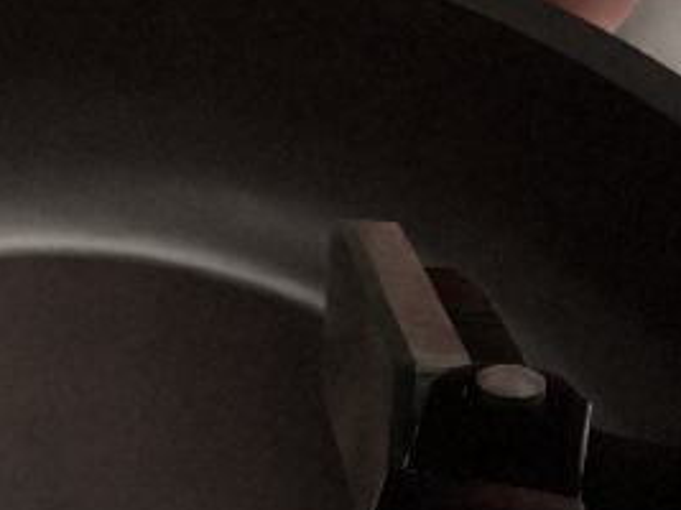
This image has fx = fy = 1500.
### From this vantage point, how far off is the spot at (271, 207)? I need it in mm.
About 269 mm.

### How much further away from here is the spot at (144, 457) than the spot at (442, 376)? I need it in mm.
About 132 mm.

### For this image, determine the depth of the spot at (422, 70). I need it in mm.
About 247 mm.

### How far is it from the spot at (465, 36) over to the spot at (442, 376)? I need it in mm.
About 125 mm.

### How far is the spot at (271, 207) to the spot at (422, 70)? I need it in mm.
About 40 mm.

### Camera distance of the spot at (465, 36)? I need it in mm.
About 239 mm.

